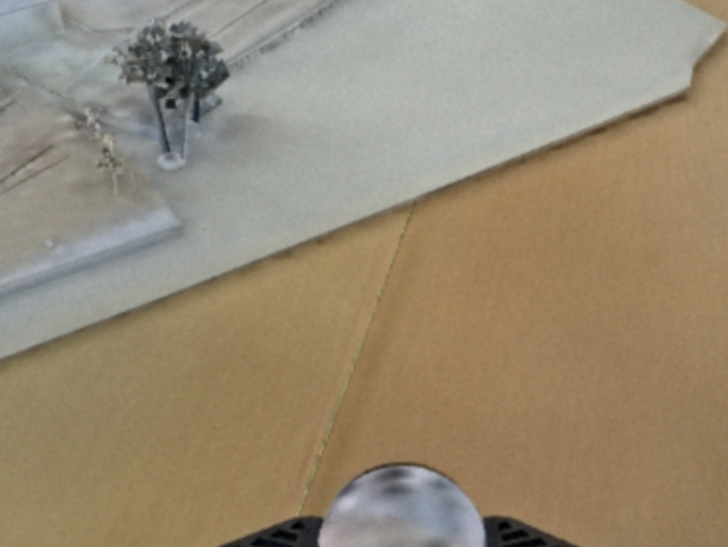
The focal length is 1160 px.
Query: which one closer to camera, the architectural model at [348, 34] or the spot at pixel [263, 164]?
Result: the spot at pixel [263, 164]
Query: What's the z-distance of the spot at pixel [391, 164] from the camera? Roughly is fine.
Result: roughly 22 inches
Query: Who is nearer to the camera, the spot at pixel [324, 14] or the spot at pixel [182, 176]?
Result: the spot at pixel [182, 176]
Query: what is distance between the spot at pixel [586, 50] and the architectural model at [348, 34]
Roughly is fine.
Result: roughly 5 inches
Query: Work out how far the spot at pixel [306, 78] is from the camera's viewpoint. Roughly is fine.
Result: roughly 25 inches
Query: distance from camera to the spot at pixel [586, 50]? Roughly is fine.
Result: roughly 25 inches
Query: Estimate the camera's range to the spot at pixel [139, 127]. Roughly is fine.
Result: roughly 23 inches
